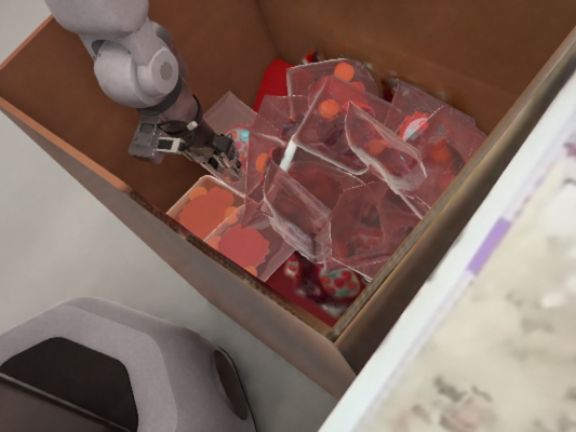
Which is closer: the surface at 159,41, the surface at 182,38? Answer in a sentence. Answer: Between the surface at 159,41 and the surface at 182,38, the one that comes first in depth is the surface at 159,41.
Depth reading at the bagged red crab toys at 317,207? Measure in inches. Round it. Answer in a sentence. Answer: The estimated depth of the bagged red crab toys at 317,207 from the camera is 34 in.
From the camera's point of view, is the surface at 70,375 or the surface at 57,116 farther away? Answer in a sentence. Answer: Looking at the surface at 57,116 and the surface at 70,375, the one further back is the surface at 70,375.
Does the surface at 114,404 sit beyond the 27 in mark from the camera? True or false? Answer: True.
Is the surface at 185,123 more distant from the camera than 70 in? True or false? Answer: False.
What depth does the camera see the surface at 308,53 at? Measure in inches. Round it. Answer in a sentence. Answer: From the look of it, the surface at 308,53 is 39 in from the camera.
